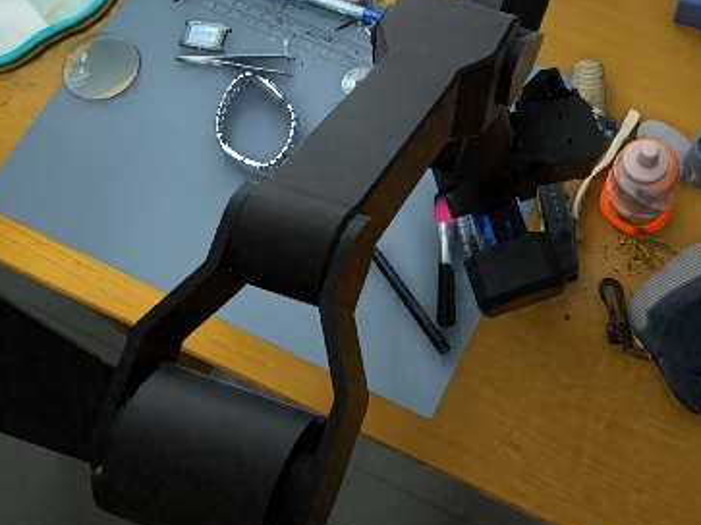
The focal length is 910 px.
range to the point at (x=447, y=226) - 75.4 centimeters
the point at (x=379, y=367) observed depth - 73.1 centimeters
the point at (x=248, y=93) observed depth - 83.9 centimeters
range to the point at (x=20, y=269) - 81.1 centimeters
depth reading for the point at (x=375, y=508) - 157.2 centimeters
the point at (x=333, y=444) depth estimate - 31.4 centimeters
sensor-to-point at (x=253, y=257) distance - 33.1 centimeters
